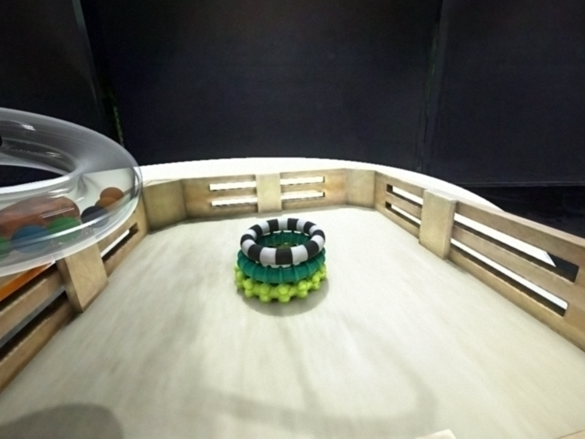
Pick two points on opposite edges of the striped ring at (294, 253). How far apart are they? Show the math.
Real size ≈ 5.7 cm
Edges: (240, 241), (324, 241)
Apparent size = 324 − 240 = 84 px
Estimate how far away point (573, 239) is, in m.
0.119
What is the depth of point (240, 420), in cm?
9.5
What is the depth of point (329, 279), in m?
0.178
